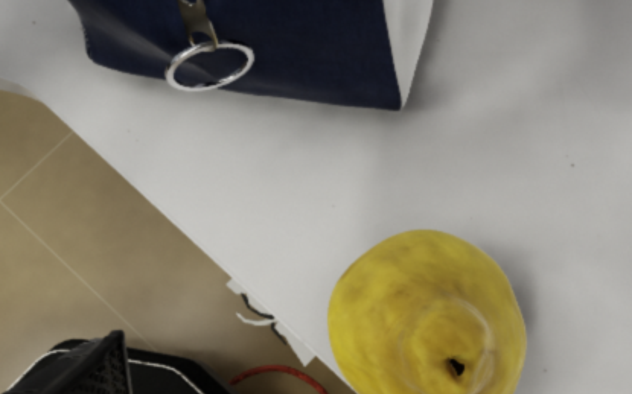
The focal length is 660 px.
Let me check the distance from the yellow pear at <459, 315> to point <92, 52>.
0.188 m
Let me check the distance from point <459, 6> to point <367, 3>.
0.101 m
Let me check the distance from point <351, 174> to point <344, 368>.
0.090 m
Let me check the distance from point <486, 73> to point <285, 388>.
0.802 m
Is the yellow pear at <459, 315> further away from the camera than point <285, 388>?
no
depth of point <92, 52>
0.284 m
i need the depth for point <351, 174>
0.281 m
